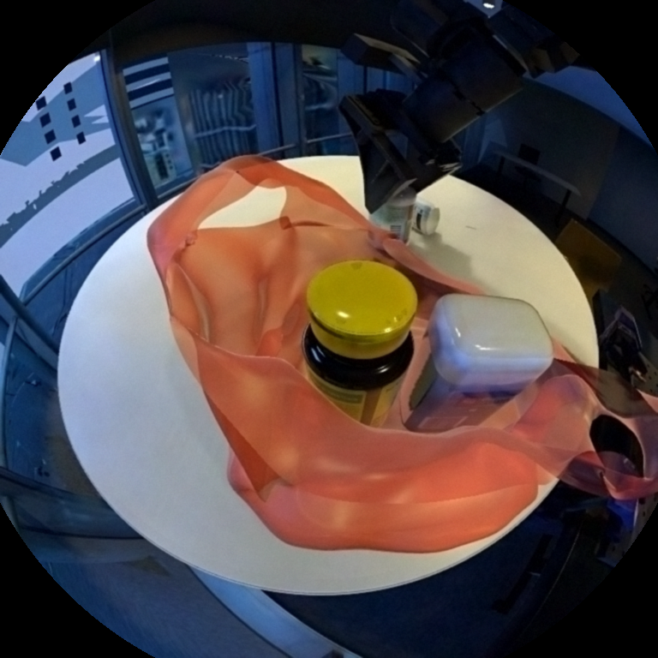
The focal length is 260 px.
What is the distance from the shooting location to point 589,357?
0.598 ft

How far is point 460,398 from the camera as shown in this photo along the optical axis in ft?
0.350

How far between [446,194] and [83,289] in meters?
0.724

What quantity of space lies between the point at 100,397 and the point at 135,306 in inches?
4.98

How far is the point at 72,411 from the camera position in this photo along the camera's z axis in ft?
0.532

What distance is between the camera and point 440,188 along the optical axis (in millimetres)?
473

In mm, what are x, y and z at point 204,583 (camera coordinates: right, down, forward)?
(-578, 1179, 663)

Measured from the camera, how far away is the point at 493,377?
3.53 inches

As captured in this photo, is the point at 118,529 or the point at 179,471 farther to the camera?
the point at 118,529

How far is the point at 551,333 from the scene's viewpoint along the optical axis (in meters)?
0.207

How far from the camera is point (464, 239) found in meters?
0.323

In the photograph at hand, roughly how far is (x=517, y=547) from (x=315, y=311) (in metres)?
1.578

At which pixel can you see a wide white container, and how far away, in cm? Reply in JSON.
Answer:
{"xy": [464, 329], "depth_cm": 9.0}

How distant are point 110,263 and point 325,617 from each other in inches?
57.13

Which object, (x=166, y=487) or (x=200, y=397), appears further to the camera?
(x=200, y=397)

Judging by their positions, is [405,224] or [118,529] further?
[118,529]

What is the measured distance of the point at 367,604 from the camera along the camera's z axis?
0.639 meters

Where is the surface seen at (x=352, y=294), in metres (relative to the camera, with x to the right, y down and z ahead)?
(0.008, -0.012, 0.086)
